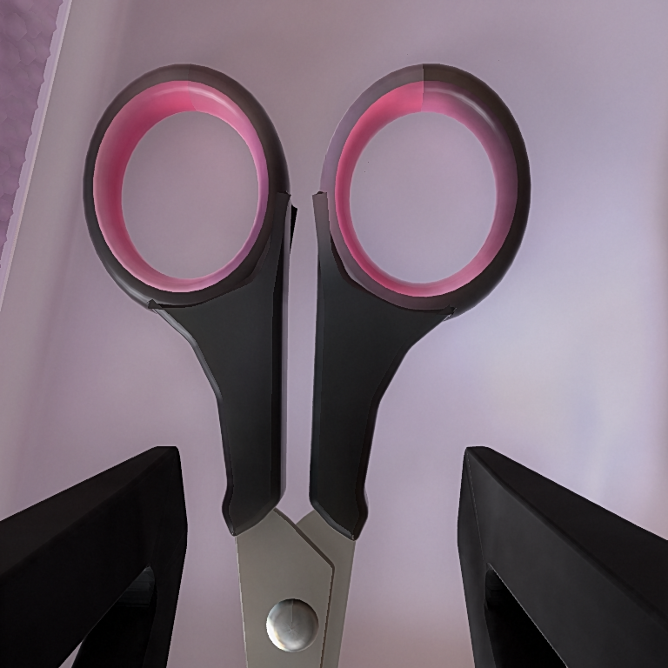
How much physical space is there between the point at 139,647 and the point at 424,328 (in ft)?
0.16

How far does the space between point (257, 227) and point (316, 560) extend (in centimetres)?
4.5

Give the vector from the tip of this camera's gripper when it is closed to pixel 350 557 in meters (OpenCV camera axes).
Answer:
(0.004, 0.011, 0.006)

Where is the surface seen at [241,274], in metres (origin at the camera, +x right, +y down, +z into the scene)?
(-0.012, -0.008, 0.087)

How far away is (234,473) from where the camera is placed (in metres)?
0.09

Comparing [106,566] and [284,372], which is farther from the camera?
[284,372]

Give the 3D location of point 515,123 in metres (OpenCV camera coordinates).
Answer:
(0.024, -0.028, 0.086)

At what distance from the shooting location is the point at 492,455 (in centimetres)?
7.3

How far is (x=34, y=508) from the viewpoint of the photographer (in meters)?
0.05

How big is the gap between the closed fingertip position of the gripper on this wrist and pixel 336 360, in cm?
1.6

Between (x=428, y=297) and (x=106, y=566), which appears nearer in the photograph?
(x=106, y=566)

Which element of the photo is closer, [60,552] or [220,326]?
[60,552]

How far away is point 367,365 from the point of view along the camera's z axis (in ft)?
0.28

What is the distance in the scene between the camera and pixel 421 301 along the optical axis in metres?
0.09

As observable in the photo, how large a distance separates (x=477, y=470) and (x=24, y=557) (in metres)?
0.05

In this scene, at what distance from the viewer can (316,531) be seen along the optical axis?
8.9cm

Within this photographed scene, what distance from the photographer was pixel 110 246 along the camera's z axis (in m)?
0.09

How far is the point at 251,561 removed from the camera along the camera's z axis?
8.8 centimetres

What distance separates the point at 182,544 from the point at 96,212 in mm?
45

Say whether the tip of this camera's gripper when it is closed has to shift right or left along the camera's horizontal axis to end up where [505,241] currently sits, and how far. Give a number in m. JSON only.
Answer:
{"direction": "right", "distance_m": 0.024}

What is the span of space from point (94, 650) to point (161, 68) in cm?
7.1

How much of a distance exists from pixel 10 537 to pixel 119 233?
5.2 centimetres

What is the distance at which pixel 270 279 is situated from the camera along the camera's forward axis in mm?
86

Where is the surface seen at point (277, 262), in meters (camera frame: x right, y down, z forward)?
(-0.007, -0.009, 0.086)

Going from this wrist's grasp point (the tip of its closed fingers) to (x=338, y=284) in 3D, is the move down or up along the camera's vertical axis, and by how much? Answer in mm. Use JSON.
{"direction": "up", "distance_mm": 26}
